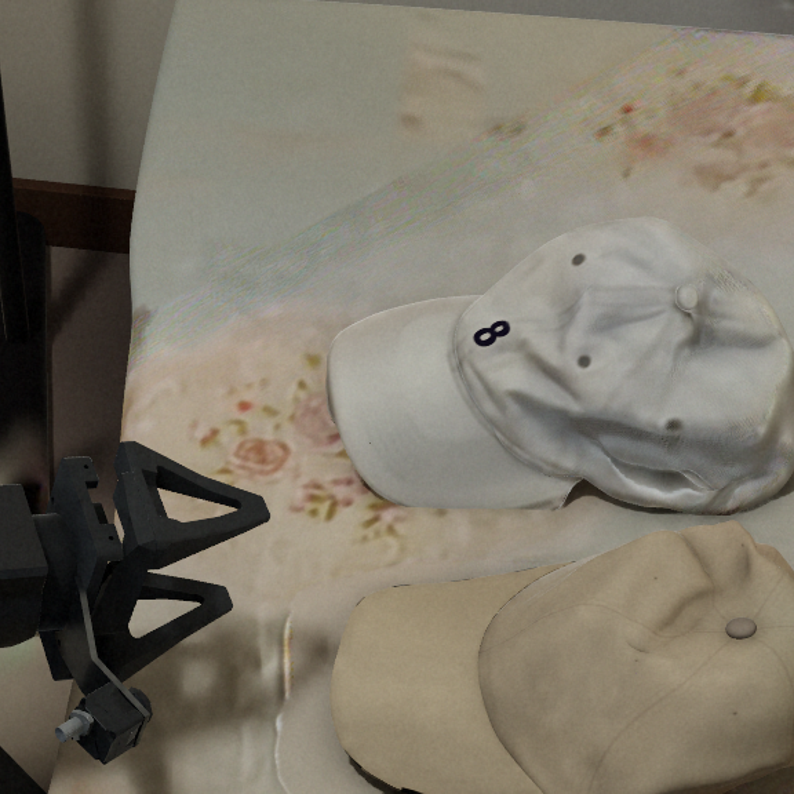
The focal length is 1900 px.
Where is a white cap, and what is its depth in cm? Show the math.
Pixel: (543, 368)
Endpoints: (560, 508), (567, 233)
Apparent span = sqrt((567 - 560)^2 + (508 - 233)^2) = 275 px
Actual span: about 16.3 cm
Distance = focal length * actual span / apparent span = 1900 * 16.3 / 275 = 112.6 cm
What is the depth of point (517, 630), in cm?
98.8
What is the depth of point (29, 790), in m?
1.299
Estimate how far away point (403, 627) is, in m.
1.027
